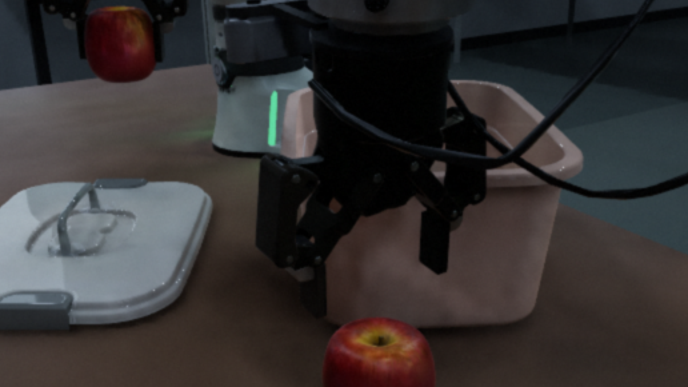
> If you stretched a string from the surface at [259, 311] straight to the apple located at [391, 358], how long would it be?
22.4 cm
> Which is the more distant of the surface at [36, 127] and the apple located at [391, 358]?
the surface at [36, 127]
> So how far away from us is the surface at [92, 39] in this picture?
71.5 cm
